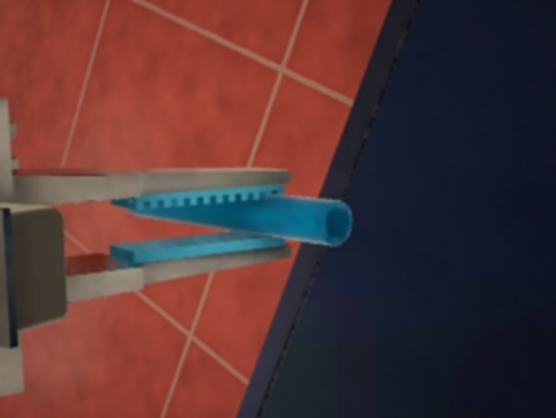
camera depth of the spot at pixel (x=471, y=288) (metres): 0.31
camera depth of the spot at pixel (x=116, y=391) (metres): 1.54
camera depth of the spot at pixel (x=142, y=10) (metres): 1.52
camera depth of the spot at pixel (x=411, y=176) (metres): 0.33
